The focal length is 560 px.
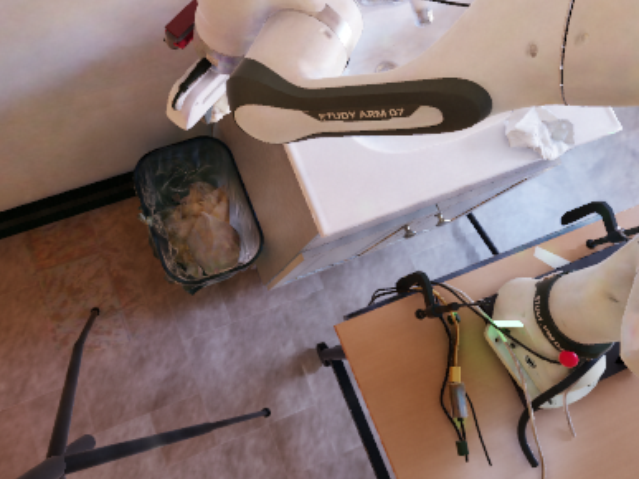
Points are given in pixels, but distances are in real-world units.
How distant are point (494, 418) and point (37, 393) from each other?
118.5 cm

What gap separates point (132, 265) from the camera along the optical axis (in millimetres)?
1622

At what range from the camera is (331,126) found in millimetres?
529

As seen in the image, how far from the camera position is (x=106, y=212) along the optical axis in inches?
64.47

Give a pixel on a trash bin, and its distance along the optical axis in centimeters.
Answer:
(184, 159), 146.6 centimeters

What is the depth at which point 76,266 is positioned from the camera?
1585 millimetres

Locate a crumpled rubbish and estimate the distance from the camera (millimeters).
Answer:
(213, 241), 1517 millimeters

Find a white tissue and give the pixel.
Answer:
(525, 121)

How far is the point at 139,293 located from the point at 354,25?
123.9cm

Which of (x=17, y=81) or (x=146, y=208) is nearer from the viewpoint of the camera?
(x=17, y=81)

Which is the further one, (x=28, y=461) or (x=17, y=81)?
(x=28, y=461)

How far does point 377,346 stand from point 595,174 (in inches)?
56.40

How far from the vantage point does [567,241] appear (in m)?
1.12

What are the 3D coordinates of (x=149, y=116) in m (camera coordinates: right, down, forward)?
(-0.415, -0.299, 1.316)

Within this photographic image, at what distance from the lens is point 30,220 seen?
156.1 cm

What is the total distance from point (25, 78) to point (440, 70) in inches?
33.10

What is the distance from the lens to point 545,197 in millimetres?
1996

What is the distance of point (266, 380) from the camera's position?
1640mm

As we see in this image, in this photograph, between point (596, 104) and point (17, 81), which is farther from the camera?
point (17, 81)

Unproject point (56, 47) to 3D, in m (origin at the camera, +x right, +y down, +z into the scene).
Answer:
(-0.463, -0.339, 0.933)
